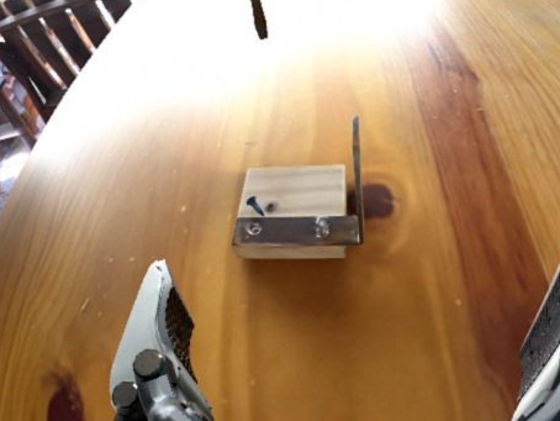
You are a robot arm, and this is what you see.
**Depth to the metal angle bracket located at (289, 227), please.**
roughly 18.2 cm

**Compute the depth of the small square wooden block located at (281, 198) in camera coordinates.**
roughly 19.6 cm

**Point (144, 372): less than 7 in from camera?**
yes

